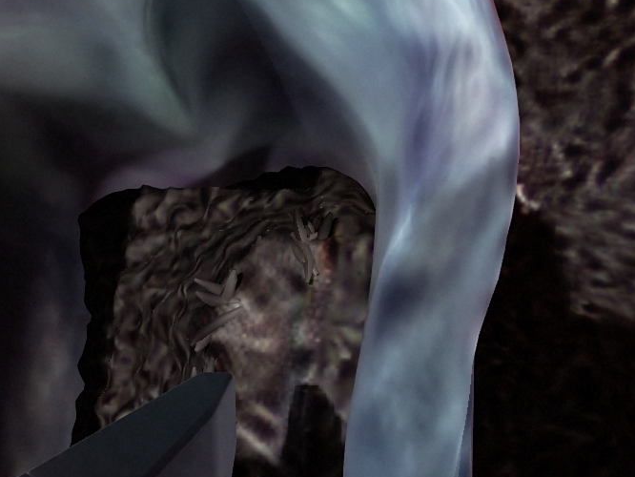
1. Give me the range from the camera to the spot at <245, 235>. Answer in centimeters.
16.2
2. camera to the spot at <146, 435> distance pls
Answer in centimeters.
8.3
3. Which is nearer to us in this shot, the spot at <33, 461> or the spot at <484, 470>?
spot at <33, 461>
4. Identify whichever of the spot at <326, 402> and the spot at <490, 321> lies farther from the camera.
spot at <490, 321>
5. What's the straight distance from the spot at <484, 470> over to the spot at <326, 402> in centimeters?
12.2
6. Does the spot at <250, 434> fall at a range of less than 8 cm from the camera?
Nope
